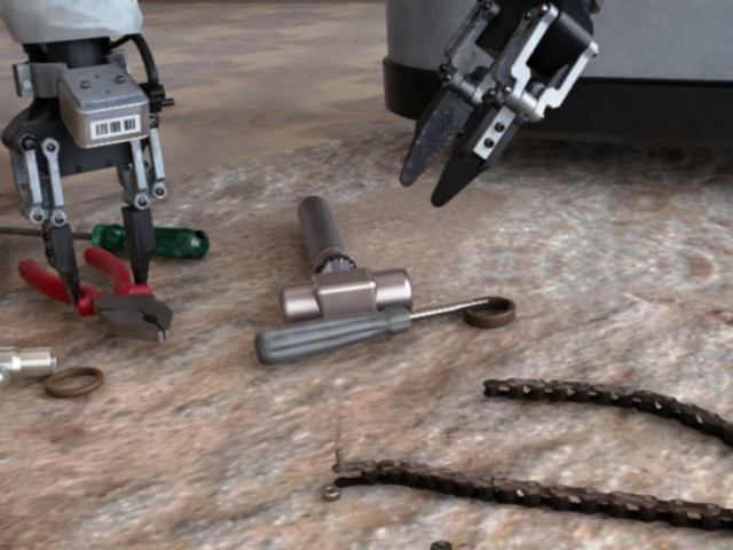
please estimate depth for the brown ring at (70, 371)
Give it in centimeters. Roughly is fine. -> ~66 centimeters.
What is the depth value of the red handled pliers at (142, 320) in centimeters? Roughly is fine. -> ~68 centimeters.
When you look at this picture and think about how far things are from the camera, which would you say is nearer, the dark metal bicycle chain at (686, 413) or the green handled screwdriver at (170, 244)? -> The dark metal bicycle chain.
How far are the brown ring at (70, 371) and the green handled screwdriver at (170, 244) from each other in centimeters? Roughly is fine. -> ~19 centimeters.
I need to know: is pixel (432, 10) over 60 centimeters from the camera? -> Yep.
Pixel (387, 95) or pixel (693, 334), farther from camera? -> Pixel (387, 95).
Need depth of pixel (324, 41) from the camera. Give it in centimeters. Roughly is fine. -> ~226 centimeters.
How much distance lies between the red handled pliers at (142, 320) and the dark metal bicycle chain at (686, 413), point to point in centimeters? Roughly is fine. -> ~31 centimeters.
